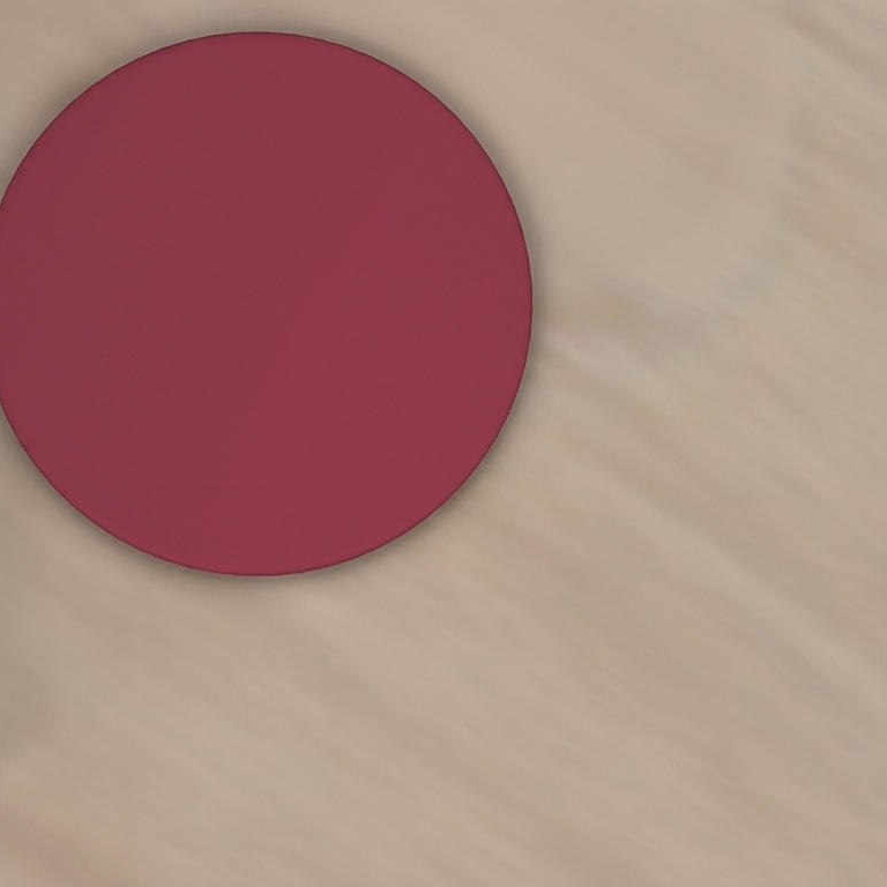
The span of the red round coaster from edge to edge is 9.0 cm.
